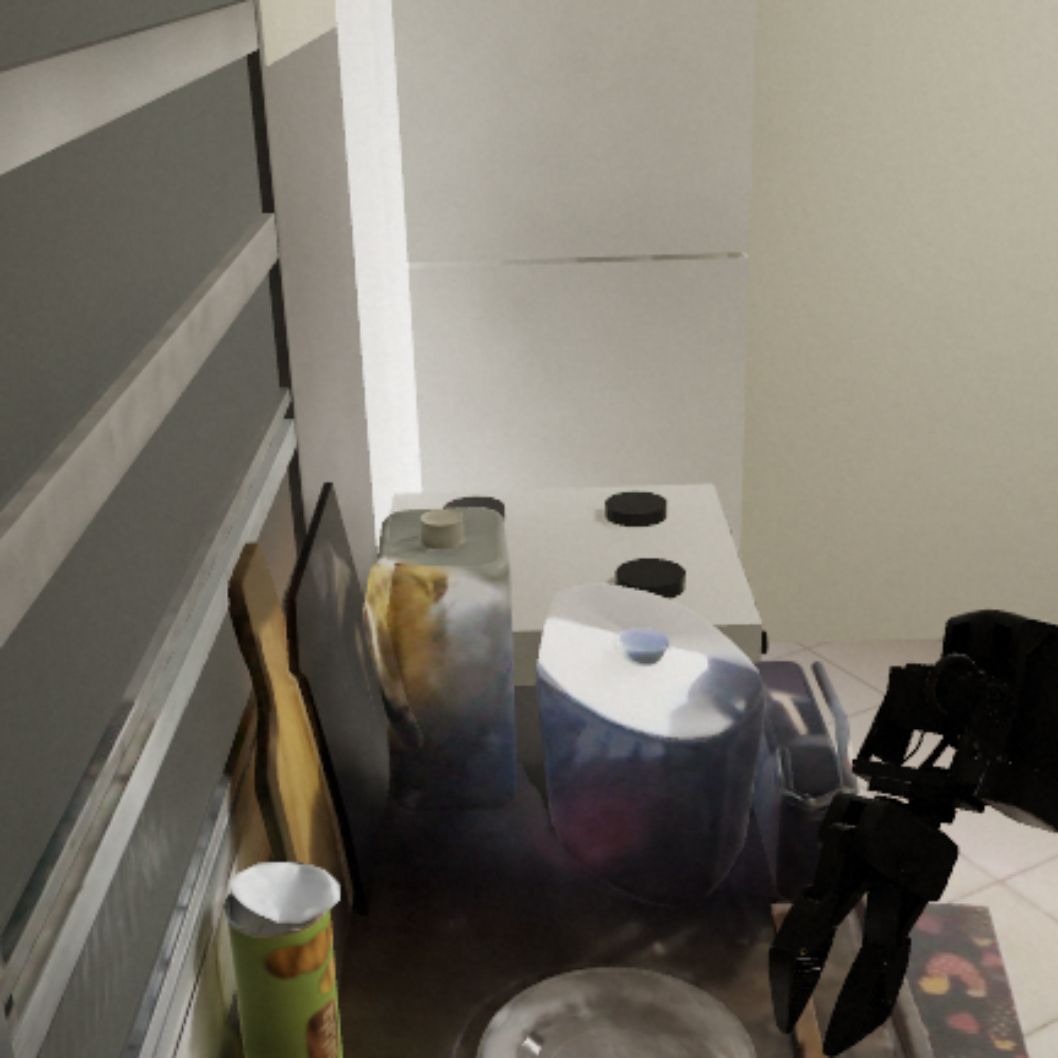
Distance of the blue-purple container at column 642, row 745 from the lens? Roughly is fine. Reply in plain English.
Somewhere near 1.3 metres.
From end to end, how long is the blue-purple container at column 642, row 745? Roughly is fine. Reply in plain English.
Best guess, 0.3 metres.
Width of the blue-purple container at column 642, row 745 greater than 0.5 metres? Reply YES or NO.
NO.
